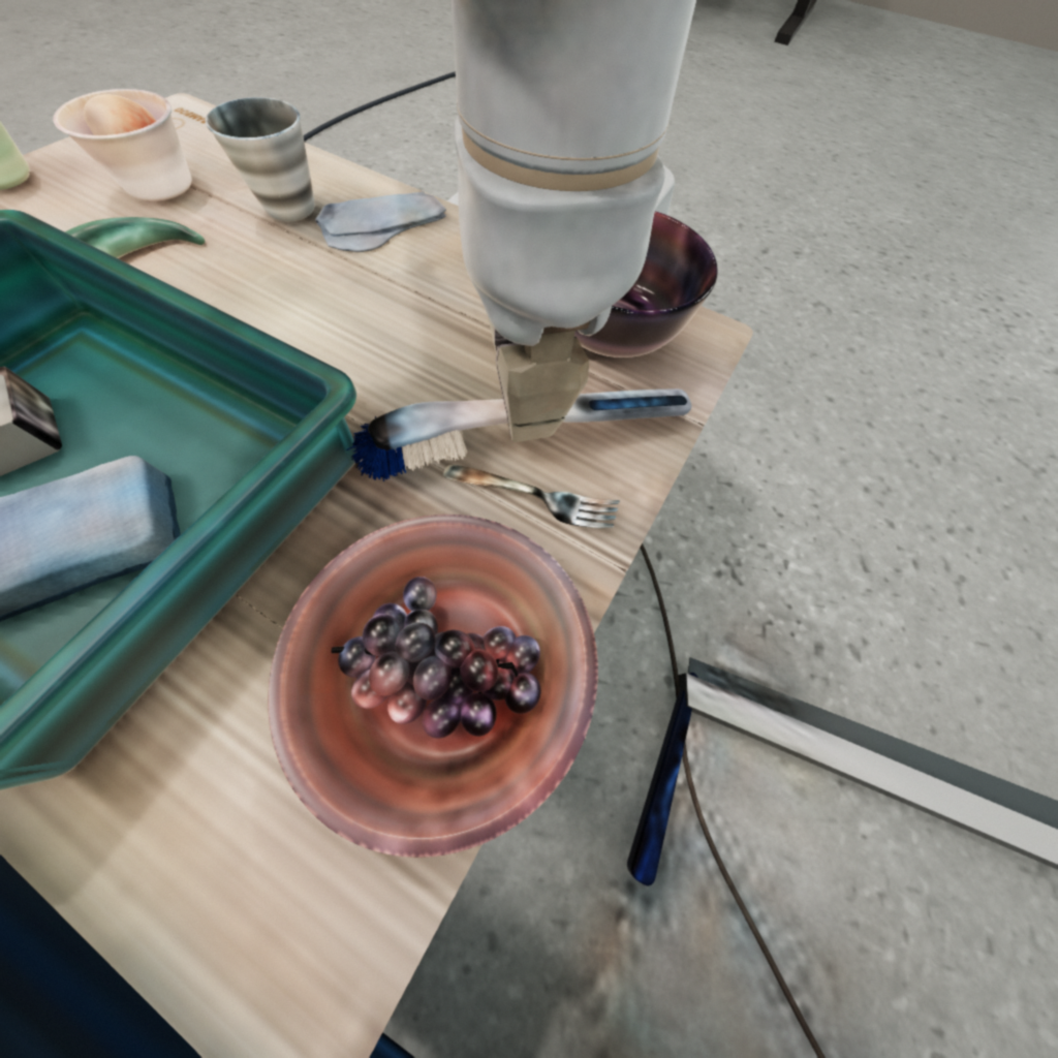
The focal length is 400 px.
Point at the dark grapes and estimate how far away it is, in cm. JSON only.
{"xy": [409, 656], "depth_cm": 20.6}
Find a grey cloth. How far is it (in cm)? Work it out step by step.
Pixel: (407, 210)
Edge pixels: (321, 230), (445, 214)
Size in the image = √((445 - 321)² + (230 - 214)²) = 125 px
Real size ≈ 12.9 cm
Depth = focal length × real size / size in the image = 400 × 12.9 / 125 = 41.3 cm
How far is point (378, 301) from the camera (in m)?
0.380
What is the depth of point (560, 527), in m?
0.290
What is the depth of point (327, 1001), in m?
0.182
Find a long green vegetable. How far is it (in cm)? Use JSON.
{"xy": [152, 230], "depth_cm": 38.4}
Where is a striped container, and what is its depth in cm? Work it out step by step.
Pixel: (273, 142)
Edge pixels: (240, 175), (302, 133)
Size in the image = √((302 - 240)² + (175 - 133)²) = 75 px
Real size ≈ 7.0 cm
Depth = focal length × real size / size in the image = 400 × 7.0 / 75 = 37.3 cm
